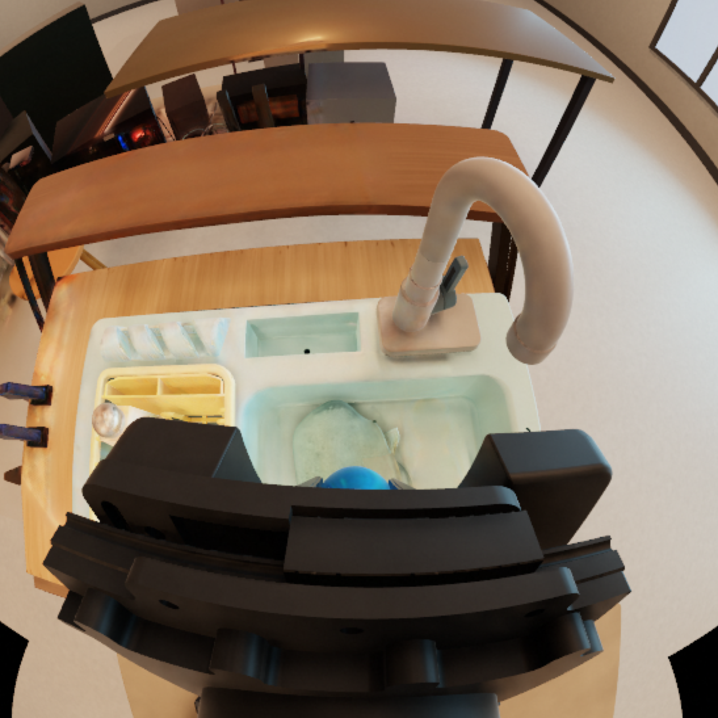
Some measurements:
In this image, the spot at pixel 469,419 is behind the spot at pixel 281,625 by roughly 295 millimeters.
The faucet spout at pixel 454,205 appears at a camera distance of 152 millimeters.
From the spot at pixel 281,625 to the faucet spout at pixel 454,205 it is 163 millimeters.
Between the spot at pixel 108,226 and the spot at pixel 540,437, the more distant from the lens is the spot at pixel 108,226.
